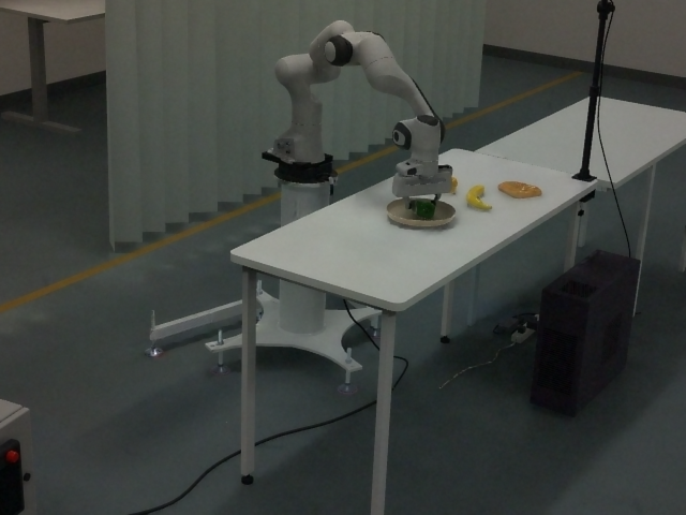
- Which is further into the scene, the power strip at (531, 323) or the golden brown pastry at (507, 188)?
A. the power strip
B. the golden brown pastry
- A
- How do the surface at (510, 155) and the surface at (370, 196) compare, which is closer to the camera?
A. the surface at (370, 196)
B. the surface at (510, 155)
- A
- For this image, is the camera closer to the surface at (519, 508) or not, when compared with the surface at (608, 362)?
A. No
B. Yes
- B
- How far is the green pepper at (424, 209) from me, looking through this camera?
A. 3.83 metres
B. 2.28 metres
- A
